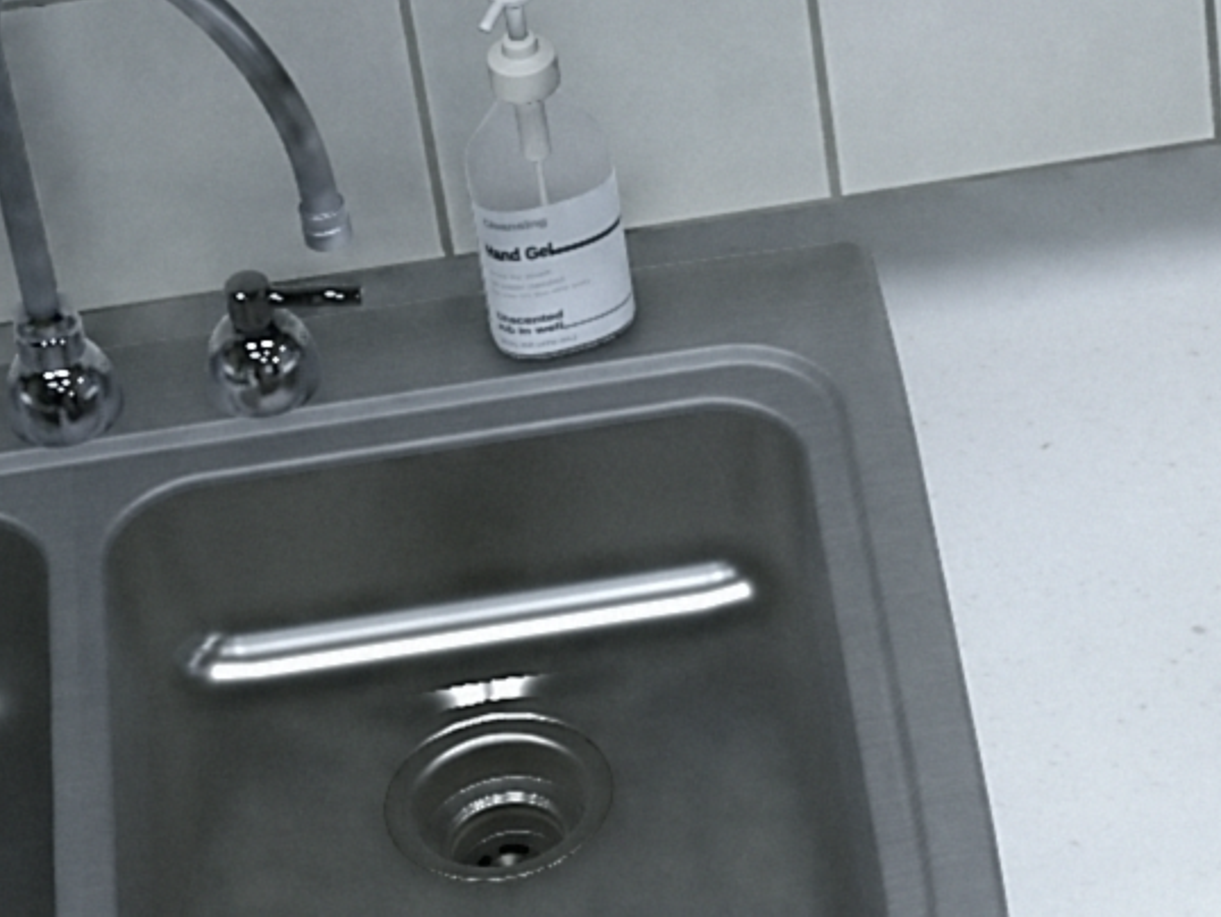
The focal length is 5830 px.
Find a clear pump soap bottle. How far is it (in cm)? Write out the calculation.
Pixel: (545, 305)
Edge pixels: (465, 175), (609, 151)
Size in the image = sqrt((609 - 465)**2 + (175 - 151)**2) = 146 px
Actual size ~ 7.2 cm
Distance from the camera = focal length * actual size / size in the image = 5830 * 7.2 / 146 = 287.5 cm
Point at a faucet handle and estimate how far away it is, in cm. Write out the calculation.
Pixel: (255, 305)
Edge pixels: (225, 300), (362, 300)
Size in the image = 362 - 225 = 137 px
Actual size ~ 6.8 cm
Distance from the camera = focal length * actual size / size in the image = 5830 * 6.8 / 137 = 289.4 cm
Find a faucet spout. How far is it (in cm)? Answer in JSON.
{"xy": [234, 39], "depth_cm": 267.7}
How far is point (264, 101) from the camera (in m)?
2.686
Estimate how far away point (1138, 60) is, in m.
3.007
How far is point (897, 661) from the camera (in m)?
2.754
